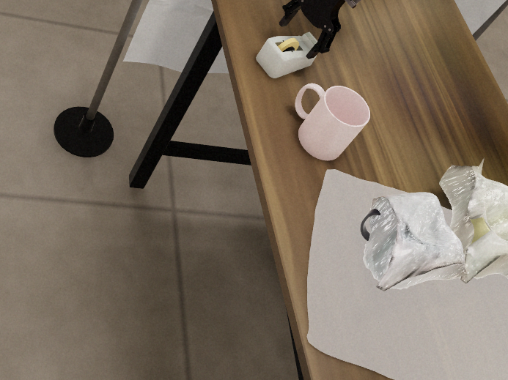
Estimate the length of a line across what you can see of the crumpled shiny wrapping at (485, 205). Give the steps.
True size ≈ 17.3 cm
Edges: (477, 166), (500, 273)
Size in pixels = √((500 − 477)² + (273 − 166)²) = 109 px
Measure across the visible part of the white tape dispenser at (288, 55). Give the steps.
True size ≈ 6.8 cm
Edges: (281, 35), (294, 71)
Size in pixels = √((294 − 281)² + (71 − 35)²) = 38 px
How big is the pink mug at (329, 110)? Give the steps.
True size ≈ 11.8 cm
Edges: (301, 144), (348, 88)
Size in pixels = √((348 − 301)² + (144 − 88)²) = 73 px
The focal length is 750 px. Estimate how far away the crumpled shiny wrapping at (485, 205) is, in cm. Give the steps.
Depth = focal length × true size / size in pixels = 750 × 17.3 / 109 = 119.0 cm
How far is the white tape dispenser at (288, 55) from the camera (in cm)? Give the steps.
Depth = focal length × true size / size in pixels = 750 × 6.8 / 38 = 134.2 cm
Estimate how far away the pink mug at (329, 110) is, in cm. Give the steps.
Depth = focal length × true size / size in pixels = 750 × 11.8 / 73 = 121.2 cm
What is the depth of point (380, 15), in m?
1.53
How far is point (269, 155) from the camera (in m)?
1.18
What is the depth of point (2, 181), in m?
1.82
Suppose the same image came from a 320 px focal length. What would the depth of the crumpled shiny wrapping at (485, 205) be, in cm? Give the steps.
Depth = focal length × true size / size in pixels = 320 × 17.3 / 109 = 50.8 cm
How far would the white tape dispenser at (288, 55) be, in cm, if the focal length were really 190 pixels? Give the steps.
Depth = focal length × true size / size in pixels = 190 × 6.8 / 38 = 34.0 cm
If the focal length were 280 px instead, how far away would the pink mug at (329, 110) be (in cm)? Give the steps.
Depth = focal length × true size / size in pixels = 280 × 11.8 / 73 = 45.3 cm
